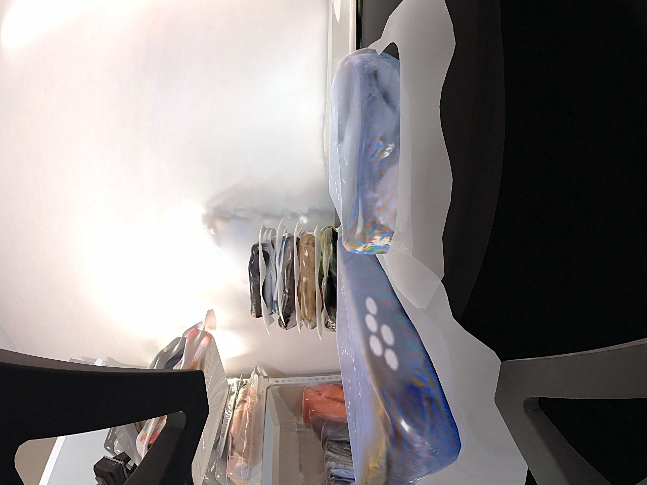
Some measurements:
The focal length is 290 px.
(1) From where this photo was taken, how far away is the bagged light blue garment seen at (x=278, y=246)?
1. 1428 mm
2. 863 mm
3. 522 mm
4. 315 mm
Solution: 3
(2) Of the spot at pixel (x=371, y=453) and the bagged brown garment seen at (x=313, y=243), which lies nearer to the camera?
1. the spot at pixel (x=371, y=453)
2. the bagged brown garment seen at (x=313, y=243)
Solution: 1
(3) How far does the spot at pixel (x=429, y=446) lie from the point of view of this shot?
1. 200 mm
2. 137 mm
3. 93 mm
Solution: 3
(4) Let me know the depth of the spot at pixel (x=215, y=353).
1. 308 mm
2. 617 mm
3. 218 mm
4. 436 mm
Solution: 4
